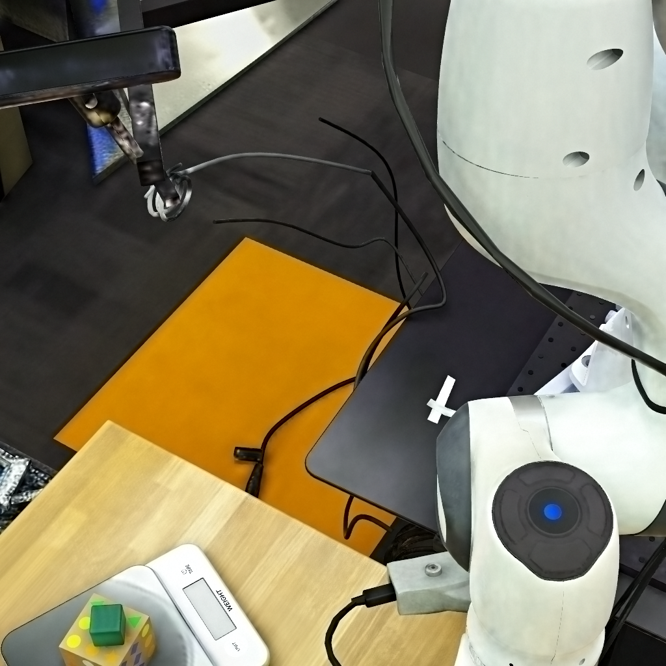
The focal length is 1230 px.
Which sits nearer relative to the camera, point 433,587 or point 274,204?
point 433,587

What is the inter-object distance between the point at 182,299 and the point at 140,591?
131.2cm

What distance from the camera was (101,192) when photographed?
260.3 centimetres

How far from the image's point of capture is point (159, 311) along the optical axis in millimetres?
2372

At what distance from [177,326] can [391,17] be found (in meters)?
1.751

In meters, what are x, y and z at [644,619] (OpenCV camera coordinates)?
(0.273, 0.251, 1.075)

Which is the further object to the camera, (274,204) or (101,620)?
(274,204)

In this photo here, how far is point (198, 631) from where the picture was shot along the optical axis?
3.611 feet

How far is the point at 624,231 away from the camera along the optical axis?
64.6cm

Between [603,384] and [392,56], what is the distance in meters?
0.563

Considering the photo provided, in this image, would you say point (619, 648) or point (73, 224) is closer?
point (619, 648)

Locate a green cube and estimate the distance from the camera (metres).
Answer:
[114, 616], 1.013 metres

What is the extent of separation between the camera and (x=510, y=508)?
70.0cm

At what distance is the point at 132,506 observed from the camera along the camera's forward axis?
1.214 m

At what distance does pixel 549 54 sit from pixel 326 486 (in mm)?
1571

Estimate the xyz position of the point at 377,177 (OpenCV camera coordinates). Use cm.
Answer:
(4.5, -15.8, 125.1)

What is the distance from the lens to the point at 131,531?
47.02 inches

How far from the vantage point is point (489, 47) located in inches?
23.03
